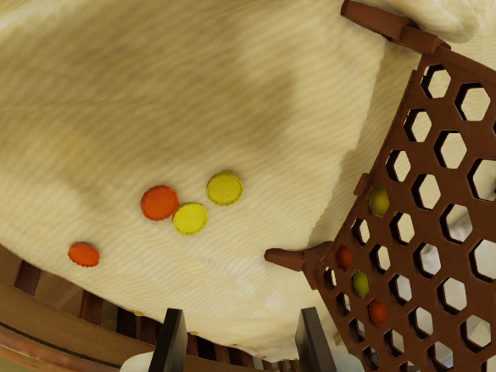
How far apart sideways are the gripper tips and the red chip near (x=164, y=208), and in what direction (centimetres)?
6.3 centimeters left

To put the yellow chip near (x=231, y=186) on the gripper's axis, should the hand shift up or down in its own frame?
up

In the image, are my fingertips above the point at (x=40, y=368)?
yes

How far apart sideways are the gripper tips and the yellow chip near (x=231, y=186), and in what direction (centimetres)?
0.8 centimeters left

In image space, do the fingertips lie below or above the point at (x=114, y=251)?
below

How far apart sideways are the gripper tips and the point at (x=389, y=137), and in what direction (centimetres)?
11.3 centimeters right

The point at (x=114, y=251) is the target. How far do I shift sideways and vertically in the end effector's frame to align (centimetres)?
11.8 centimeters left, 3.2 centimeters down

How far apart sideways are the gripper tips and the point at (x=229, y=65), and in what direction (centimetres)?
0.7 centimeters left

